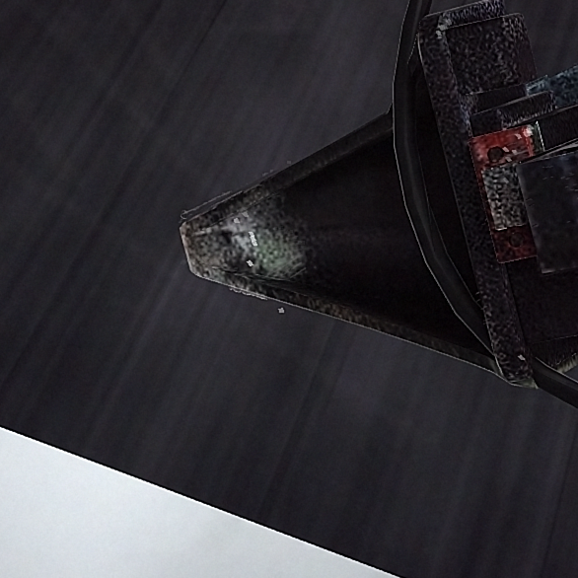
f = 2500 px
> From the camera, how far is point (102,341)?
I'd estimate 1.75 m.
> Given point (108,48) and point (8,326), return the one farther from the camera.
Point (108,48) is farther.
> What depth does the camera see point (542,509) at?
1.74 m.
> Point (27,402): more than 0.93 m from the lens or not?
yes
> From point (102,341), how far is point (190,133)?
Estimated: 0.29 m.
